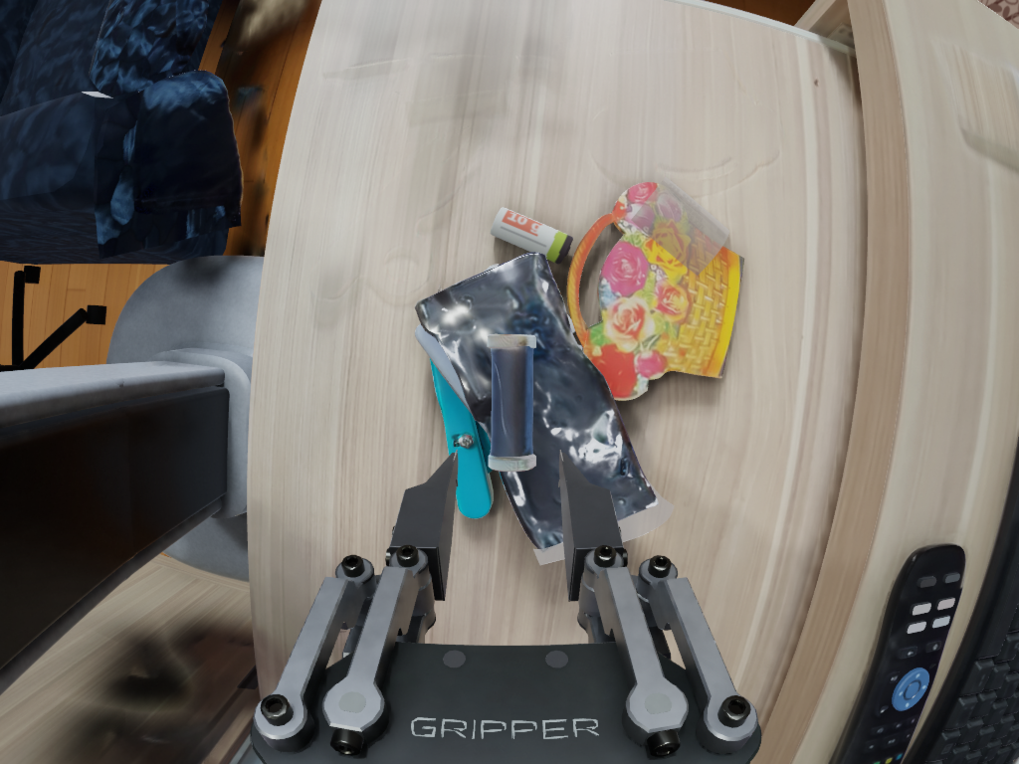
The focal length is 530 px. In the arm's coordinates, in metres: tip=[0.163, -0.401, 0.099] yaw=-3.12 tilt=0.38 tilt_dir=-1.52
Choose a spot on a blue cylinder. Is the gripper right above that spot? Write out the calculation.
Blue cylinder: at (514, 443)
Where the gripper would land: (508, 441)
Gap right in the image: about 0.002 m
Gap up in the image: about -0.001 m
Image right, in the arm's axes = (cos(yaw), sin(yaw)) = (cos(-3.12), sin(-3.12)) = (-1.000, -0.022)
Image up, in the arm's axes = (-sin(yaw), cos(yaw)) = (0.022, -1.000)
Move = gap right * image right + gap up * image up = 0.002 * (-1.000, -0.022) + (-0.001) * (0.022, -1.000) = (-0.002, 0.001) m
Target = tip + move = (0.163, -0.401) + (-0.002, 0.001) = (0.161, -0.400) m
Distance to move = sqrt((-0.002)^2 + 0.001^2) = 0.002 m
Lined up (within 0.02 m)? 0.002 < 0.02, so yes
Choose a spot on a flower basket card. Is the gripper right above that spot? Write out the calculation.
Flower basket card: at (652, 340)
Where the gripper would land: (508, 441)
Gap right in the image: about 0.071 m
Gap up in the image: about 0.042 m
Image right, in the arm's axes = (cos(yaw), sin(yaw)) = (cos(-3.12), sin(-3.12)) = (-1.000, -0.022)
Image up, in the arm's axes = (-sin(yaw), cos(yaw)) = (0.022, -1.000)
Move = gap right * image right + gap up * image up = 0.071 * (-1.000, -0.022) + 0.042 * (0.022, -1.000) = (-0.070, -0.044) m
Target = tip + move = (0.163, -0.401) + (-0.070, -0.044) = (0.093, -0.445) m
Distance to move = sqrt((-0.070)^2 + (-0.044)^2) = 0.083 m
Lined up (within 0.02 m)? 0.083 >= 0.02, so no
